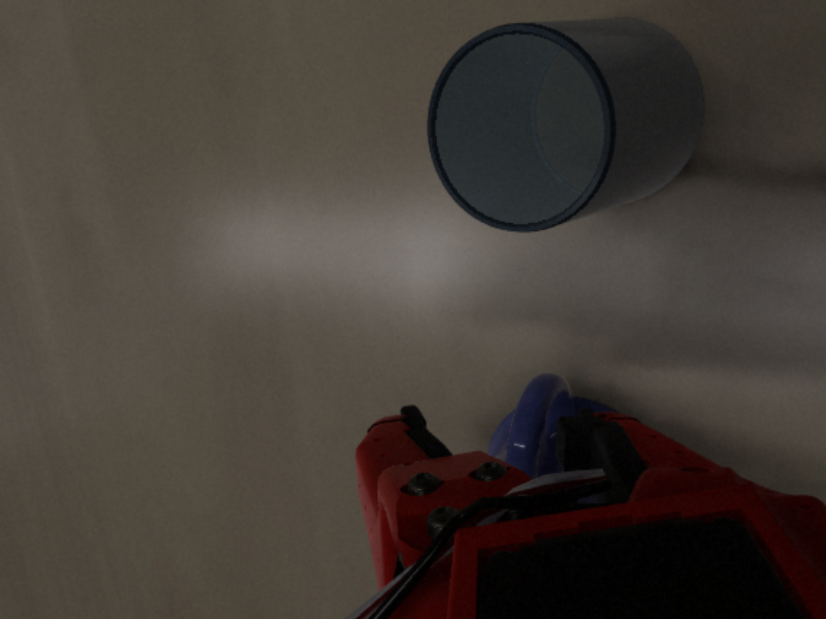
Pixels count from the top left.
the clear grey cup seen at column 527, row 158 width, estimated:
3.5 cm
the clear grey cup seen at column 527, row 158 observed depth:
12.4 cm
